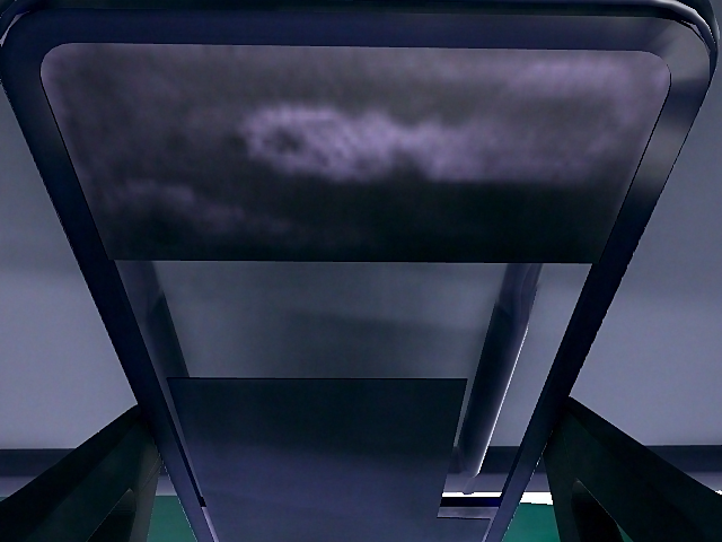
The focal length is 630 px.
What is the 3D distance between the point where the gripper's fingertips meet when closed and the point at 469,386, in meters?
0.075

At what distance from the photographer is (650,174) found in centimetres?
6.9

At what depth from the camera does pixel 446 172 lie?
0.069m

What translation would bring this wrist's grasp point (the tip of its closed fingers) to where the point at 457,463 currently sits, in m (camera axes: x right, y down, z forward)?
(0.034, 0.034, 0.090)

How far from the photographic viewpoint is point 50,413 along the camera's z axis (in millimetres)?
189

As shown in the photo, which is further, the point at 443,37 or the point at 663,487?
the point at 663,487

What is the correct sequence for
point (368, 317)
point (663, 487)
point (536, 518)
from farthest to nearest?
point (536, 518)
point (368, 317)
point (663, 487)

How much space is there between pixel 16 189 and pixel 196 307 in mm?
48

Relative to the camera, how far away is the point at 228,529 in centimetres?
13.6

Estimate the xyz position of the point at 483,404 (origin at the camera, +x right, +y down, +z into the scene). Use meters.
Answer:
(0.035, 0.038, 0.178)

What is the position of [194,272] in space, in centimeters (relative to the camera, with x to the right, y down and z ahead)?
(-3.9, 0.0, 14.7)

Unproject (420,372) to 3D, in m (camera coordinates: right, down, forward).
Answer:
(0.017, 0.029, 0.177)

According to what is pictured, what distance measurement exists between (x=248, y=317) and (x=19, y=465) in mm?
106

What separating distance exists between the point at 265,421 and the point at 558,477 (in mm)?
52

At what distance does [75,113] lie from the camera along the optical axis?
63 millimetres

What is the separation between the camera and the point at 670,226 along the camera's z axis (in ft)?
0.455

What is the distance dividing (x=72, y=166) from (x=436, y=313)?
0.106 meters

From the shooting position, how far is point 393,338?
16.6cm

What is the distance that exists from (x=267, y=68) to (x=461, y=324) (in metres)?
0.113

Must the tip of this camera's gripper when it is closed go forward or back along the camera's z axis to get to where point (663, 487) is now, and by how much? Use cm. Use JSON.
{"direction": "back", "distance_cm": 3.7}

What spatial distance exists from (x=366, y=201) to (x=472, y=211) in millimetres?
13

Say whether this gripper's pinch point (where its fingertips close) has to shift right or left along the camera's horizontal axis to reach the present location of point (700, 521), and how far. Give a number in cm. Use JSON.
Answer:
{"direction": "right", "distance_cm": 4.0}

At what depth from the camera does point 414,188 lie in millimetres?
71

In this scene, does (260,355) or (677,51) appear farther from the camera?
(260,355)

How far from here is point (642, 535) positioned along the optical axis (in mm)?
81

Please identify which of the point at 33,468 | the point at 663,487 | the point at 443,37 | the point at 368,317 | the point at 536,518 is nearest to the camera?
the point at 443,37

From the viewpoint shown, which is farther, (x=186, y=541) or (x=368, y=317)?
(x=186, y=541)
